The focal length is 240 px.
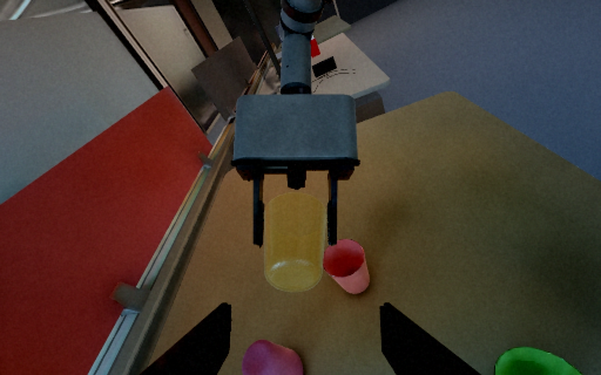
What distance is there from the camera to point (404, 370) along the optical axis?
0.106 m

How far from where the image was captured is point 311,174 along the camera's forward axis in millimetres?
791

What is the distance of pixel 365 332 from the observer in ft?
1.288

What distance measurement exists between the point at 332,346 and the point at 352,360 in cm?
3.8

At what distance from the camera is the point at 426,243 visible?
46.0 cm

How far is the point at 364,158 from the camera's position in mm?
734

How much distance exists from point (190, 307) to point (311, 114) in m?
0.555

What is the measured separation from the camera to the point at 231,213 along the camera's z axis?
814 mm

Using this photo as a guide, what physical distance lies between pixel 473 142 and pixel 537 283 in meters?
0.364

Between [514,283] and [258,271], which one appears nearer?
[514,283]

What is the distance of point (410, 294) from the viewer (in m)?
0.406

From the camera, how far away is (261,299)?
52.0 cm

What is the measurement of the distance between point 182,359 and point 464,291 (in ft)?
1.404

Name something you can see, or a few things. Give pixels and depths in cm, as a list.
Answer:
- red plastic cup (351, 264): 47.4 cm
- yellow plastic cup (306, 213): 24.9 cm

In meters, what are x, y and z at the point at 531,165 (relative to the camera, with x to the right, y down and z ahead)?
(0.464, -0.044, 0.488)

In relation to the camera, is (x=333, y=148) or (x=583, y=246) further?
(x=583, y=246)

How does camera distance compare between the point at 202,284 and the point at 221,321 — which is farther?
the point at 202,284

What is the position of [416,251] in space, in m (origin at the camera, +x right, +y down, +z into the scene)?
(0.218, 0.120, 0.456)
